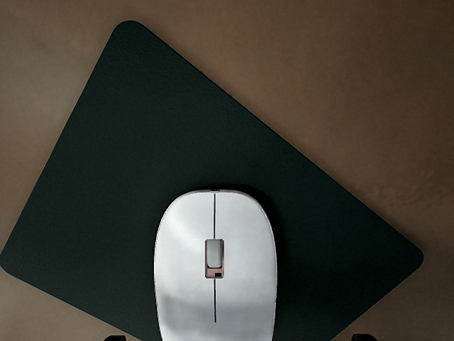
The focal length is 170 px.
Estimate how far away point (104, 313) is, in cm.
11.1
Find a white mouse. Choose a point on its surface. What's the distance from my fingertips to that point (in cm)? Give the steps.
Where the fingertips would meet: pixel (236, 312), depth ≈ 7.9 cm
White mouse: pixel (194, 259), depth ≈ 7.6 cm
Forward = object depth − fingertip depth = 7.6 − 7.9 = -0.3 cm
Right of the fingertips ≈ -1.9 cm
Down from the fingertips ≈ -2.7 cm
Straight-line distance = √(forward² + right² + down²) = √((-0.3)² + (-1.9)² + (-2.7)²) = 3.3 cm
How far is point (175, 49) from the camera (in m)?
0.078
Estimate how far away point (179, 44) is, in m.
0.077
